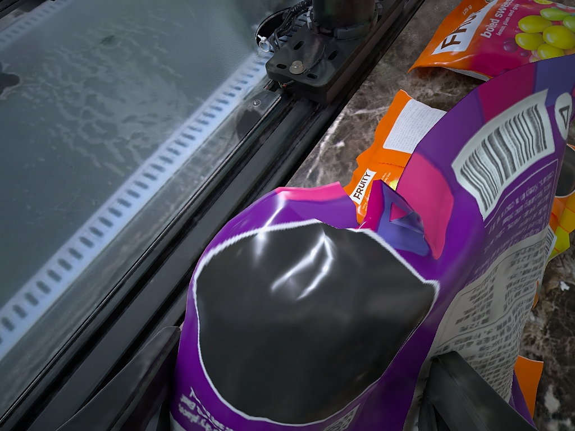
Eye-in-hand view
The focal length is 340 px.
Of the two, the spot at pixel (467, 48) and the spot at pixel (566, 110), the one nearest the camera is the spot at pixel (566, 110).
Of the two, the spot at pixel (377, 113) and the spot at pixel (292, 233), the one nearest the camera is the spot at pixel (292, 233).
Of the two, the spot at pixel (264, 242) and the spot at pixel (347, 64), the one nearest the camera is the spot at pixel (264, 242).
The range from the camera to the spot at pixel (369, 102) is 328 mm.
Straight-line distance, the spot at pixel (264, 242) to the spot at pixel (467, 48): 326 mm.
